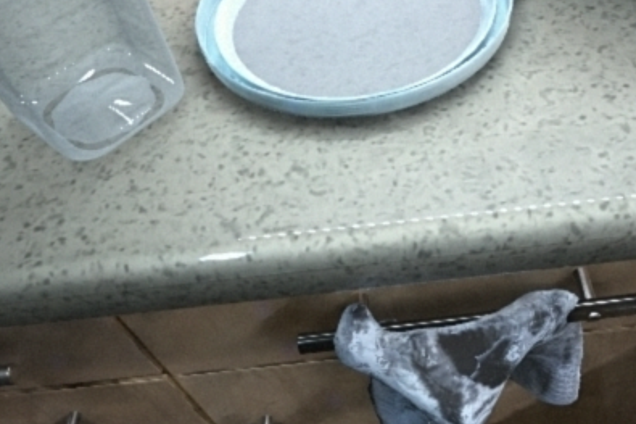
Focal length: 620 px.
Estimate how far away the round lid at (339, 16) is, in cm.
37.6
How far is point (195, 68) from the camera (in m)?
0.363
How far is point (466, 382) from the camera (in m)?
0.310
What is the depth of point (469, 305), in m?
0.388
